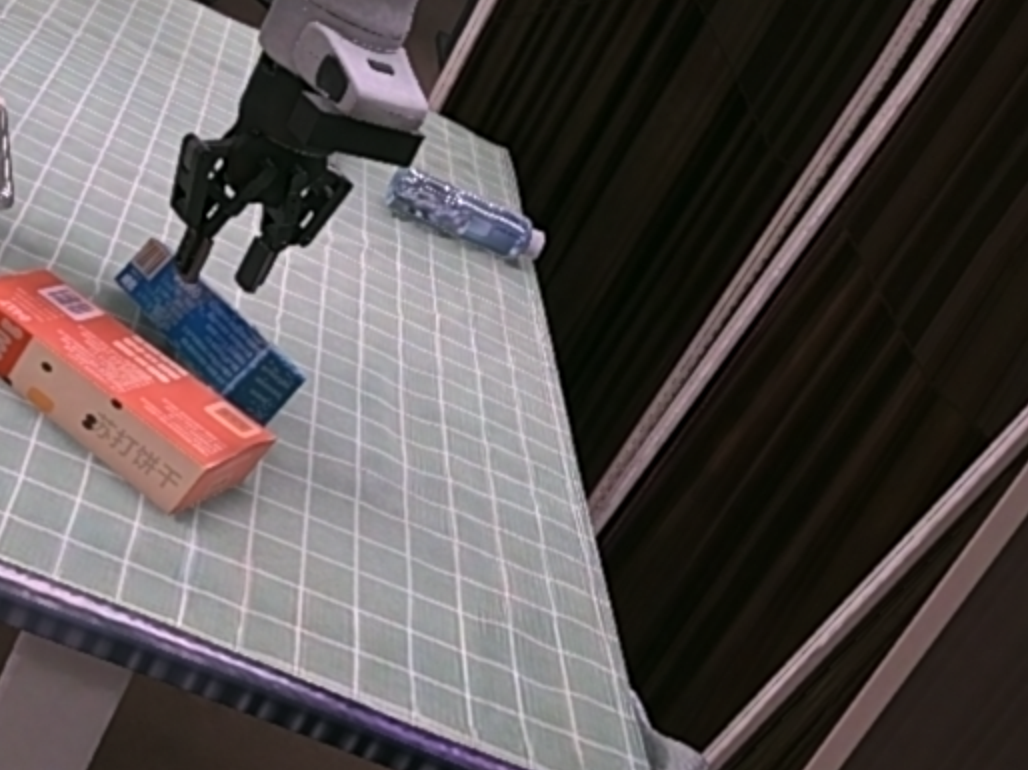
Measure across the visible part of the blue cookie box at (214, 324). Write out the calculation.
Physical size: about 5.1 cm
Edges: (184, 358), (232, 306)
Size in the image = sqrt((232 - 184)^2 + (358 - 306)^2) = 71 px
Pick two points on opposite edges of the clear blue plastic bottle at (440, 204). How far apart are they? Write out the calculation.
Physical size: about 16.3 cm
Edges: (390, 183), (528, 243)
Size in the image = sqrt((528 - 390)^2 + (243 - 183)^2) = 150 px
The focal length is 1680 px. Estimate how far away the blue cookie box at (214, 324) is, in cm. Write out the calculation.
Distance from the camera = focal length * physical size / size in the image = 1680 * 5.1 / 71 = 120.7 cm
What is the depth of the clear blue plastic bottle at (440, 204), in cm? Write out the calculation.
Distance from the camera = focal length * physical size / size in the image = 1680 * 16.3 / 150 = 182.6 cm
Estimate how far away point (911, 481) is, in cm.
158.5
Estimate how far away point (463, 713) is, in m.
1.038
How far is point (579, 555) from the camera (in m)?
1.299
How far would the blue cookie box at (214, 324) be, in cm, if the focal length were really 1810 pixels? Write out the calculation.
Distance from the camera = focal length * physical size / size in the image = 1810 * 5.1 / 71 = 130.0 cm
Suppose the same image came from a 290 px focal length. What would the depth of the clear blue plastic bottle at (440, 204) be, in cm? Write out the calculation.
Distance from the camera = focal length * physical size / size in the image = 290 * 16.3 / 150 = 31.5 cm
